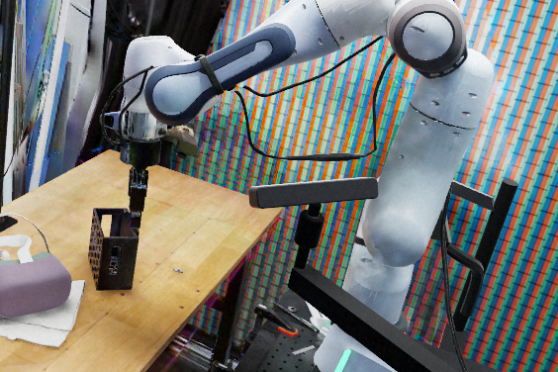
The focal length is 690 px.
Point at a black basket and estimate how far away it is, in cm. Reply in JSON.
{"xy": [117, 252], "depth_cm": 161.8}
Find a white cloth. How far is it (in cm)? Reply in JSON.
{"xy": [56, 319], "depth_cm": 136.9}
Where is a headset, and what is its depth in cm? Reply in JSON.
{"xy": [23, 278], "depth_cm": 132.8}
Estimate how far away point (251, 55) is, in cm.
107.3
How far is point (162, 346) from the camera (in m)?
1.360
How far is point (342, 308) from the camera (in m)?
0.862
